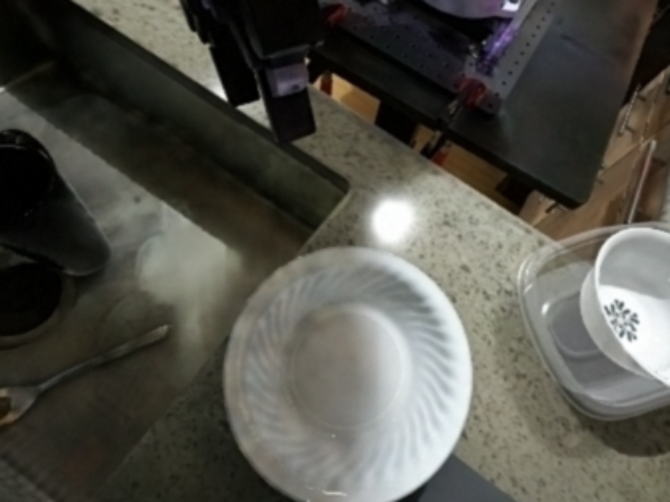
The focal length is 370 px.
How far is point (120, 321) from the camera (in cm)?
43.1
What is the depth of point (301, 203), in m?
0.48
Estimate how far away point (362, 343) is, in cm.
31.4
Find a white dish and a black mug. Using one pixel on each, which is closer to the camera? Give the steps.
White dish: pixel (346, 435), depth ≈ 28.2 cm
Black mug: pixel (37, 211), depth ≈ 31.3 cm
Depths: 28.2 < 31.3
Closer: white dish
